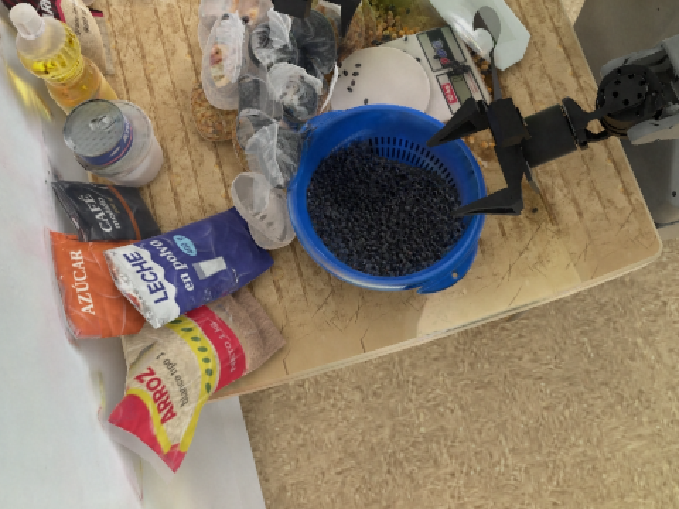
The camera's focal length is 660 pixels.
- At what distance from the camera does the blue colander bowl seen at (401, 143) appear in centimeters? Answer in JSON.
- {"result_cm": 96.0}
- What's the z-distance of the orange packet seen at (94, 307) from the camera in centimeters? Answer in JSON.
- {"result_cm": 82.4}
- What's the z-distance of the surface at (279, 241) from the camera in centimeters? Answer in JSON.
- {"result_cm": 89.5}
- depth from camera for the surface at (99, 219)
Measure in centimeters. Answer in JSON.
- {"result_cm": 89.2}
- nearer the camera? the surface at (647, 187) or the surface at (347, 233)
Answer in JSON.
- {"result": "surface at (347, 233)"}
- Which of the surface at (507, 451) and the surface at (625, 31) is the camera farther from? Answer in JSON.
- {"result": "surface at (507, 451)"}
